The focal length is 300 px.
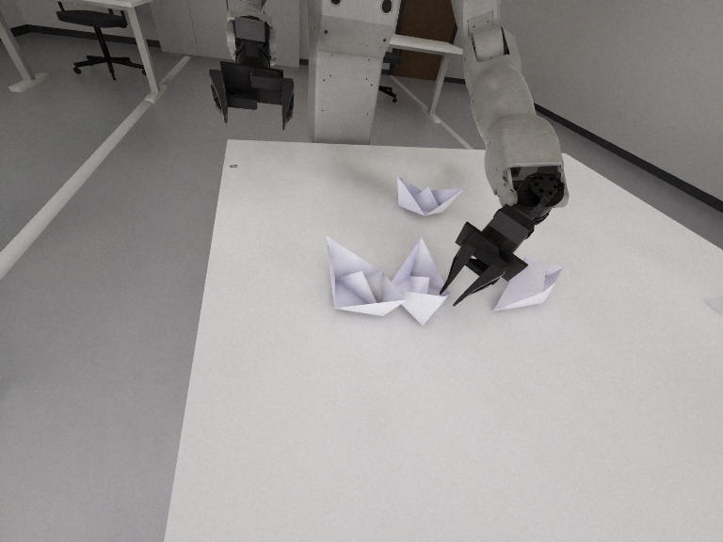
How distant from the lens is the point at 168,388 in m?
1.022

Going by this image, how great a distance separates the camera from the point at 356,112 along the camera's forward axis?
0.893 m

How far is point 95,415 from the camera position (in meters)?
0.934

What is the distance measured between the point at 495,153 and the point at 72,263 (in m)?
1.744

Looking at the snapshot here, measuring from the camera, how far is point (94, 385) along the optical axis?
99.6 cm

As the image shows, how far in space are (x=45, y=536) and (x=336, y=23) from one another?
4.658ft

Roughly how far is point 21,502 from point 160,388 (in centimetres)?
37.1

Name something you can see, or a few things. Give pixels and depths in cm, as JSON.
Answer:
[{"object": "paper boat", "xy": [516, 294], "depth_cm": 47.9}, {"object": "folded paper", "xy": [424, 202], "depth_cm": 68.0}]

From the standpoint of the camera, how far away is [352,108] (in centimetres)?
88.3

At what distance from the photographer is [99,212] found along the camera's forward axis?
63.48 inches

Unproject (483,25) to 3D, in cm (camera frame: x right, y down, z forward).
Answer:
(28.0, -56.4, 69.1)

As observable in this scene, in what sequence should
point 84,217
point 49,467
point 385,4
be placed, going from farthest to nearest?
point 84,217 > point 49,467 > point 385,4

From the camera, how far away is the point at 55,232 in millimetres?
1460

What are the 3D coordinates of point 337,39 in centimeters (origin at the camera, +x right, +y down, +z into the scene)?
(-5.9, -57.0, 73.8)

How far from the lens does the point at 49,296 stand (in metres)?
1.207

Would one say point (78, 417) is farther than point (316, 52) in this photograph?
Yes

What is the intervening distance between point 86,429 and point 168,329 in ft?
1.228

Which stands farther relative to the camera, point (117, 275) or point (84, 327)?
point (117, 275)
